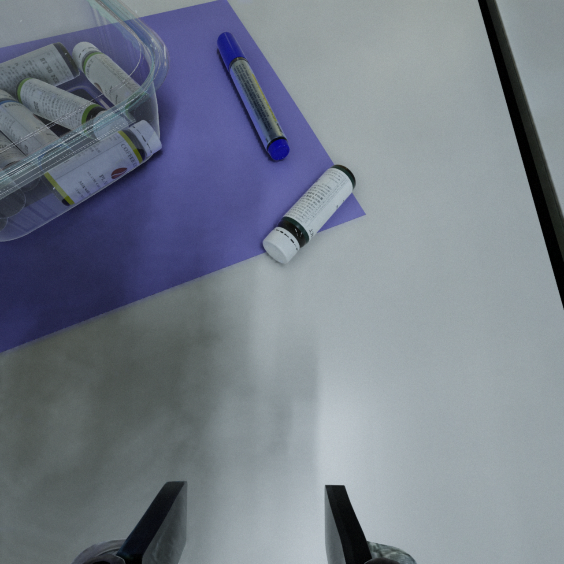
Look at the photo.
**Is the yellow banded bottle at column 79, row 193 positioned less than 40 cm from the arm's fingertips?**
yes

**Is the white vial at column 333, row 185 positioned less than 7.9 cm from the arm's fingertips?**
no

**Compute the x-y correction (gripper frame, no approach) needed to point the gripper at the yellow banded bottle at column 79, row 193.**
12.2 cm left; 14.4 cm up

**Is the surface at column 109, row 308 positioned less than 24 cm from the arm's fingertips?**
yes

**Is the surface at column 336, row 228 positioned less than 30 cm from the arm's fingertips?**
yes

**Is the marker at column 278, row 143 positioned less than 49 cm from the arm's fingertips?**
yes

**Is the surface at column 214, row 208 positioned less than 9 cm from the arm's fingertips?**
no

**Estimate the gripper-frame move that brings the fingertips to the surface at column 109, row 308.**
9.8 cm left; 7.0 cm up; 8.3 cm forward

